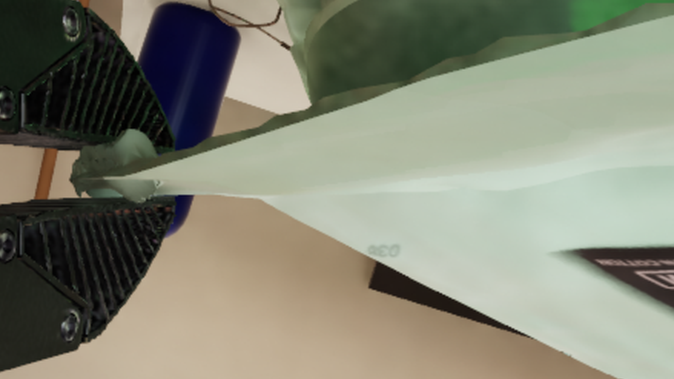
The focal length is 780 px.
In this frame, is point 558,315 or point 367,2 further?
point 558,315

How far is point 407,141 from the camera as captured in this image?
10.8 centimetres

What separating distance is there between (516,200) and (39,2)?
5.01 inches

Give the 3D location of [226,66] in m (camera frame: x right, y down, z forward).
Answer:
(-0.080, -0.090, 0.588)

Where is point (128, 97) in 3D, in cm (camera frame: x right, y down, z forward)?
(-4.4, -1.9, 17.2)

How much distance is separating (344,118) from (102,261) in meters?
0.09

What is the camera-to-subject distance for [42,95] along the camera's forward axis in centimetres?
14.1

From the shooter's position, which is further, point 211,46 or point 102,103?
point 211,46

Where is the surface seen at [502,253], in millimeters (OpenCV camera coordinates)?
(59, 23, 272)

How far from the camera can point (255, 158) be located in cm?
12.4

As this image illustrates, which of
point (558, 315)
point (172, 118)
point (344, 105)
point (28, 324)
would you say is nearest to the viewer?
point (344, 105)

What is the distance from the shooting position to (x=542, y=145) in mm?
102

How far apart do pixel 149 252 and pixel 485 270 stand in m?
0.16

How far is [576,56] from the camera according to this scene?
63 mm

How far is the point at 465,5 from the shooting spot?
5.89 inches

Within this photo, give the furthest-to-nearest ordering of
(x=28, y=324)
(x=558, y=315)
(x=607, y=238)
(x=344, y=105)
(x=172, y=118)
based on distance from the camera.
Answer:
1. (x=172, y=118)
2. (x=558, y=315)
3. (x=607, y=238)
4. (x=28, y=324)
5. (x=344, y=105)

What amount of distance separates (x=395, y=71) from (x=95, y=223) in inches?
3.02

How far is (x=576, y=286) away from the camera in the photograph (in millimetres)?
279

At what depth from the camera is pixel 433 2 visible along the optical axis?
0.511ft

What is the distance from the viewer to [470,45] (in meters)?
0.16

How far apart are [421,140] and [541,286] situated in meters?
0.20

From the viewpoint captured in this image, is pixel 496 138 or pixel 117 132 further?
pixel 117 132
